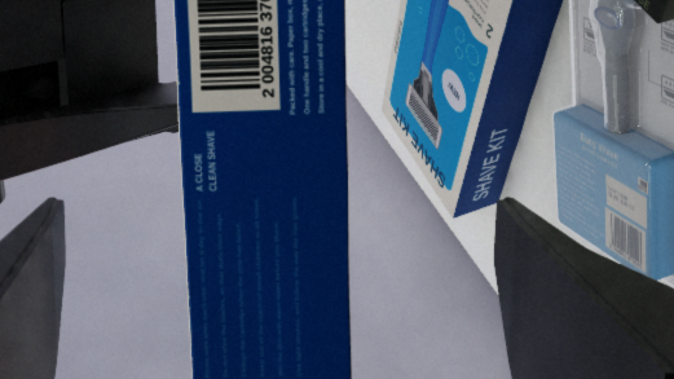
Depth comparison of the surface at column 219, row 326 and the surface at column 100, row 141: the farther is the surface at column 100, row 141.
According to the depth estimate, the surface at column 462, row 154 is 0.72 m from the camera.
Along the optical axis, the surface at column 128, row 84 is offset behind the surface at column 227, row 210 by 0.23 m.
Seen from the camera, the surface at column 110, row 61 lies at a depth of 0.47 m.
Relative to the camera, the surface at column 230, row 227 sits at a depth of 0.24 m.
